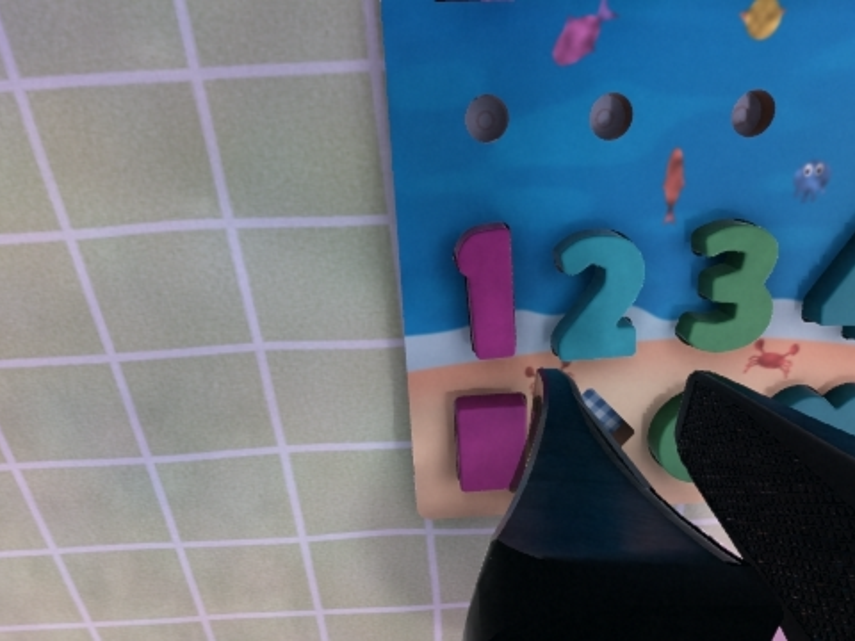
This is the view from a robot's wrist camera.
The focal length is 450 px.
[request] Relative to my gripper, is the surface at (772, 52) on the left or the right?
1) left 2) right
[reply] 2
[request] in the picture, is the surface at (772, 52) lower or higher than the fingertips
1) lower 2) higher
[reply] 2
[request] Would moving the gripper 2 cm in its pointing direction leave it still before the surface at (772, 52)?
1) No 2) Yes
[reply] 2
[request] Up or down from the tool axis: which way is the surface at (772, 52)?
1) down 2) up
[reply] 2
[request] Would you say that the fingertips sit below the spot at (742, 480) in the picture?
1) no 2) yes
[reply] 1
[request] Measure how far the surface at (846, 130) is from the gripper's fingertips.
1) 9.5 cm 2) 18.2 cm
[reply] 1
